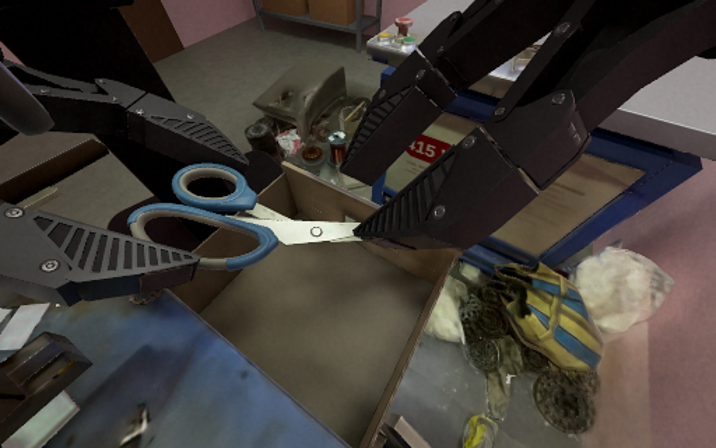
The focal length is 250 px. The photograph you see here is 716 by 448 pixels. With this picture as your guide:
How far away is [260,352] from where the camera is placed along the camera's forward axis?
0.856 feet

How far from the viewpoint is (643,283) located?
26.15 inches

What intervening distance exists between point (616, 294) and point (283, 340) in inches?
36.49

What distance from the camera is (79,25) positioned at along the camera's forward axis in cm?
36.0

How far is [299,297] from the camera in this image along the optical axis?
0.968 ft

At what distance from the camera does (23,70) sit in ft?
0.447

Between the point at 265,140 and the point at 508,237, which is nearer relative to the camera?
the point at 508,237

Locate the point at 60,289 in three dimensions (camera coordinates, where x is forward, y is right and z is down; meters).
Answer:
(0.100, -0.120, 0.026)

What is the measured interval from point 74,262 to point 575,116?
7.58 inches

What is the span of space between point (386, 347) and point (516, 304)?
631mm

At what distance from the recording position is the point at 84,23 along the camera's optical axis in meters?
0.362

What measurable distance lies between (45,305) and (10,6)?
30.0 cm

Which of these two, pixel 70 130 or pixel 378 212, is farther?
pixel 70 130

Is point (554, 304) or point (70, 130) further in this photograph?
point (554, 304)

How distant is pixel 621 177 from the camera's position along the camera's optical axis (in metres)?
0.497

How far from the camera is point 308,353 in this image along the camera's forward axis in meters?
0.260

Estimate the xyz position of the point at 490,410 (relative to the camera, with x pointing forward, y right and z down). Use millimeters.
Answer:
(763, 408, 576)
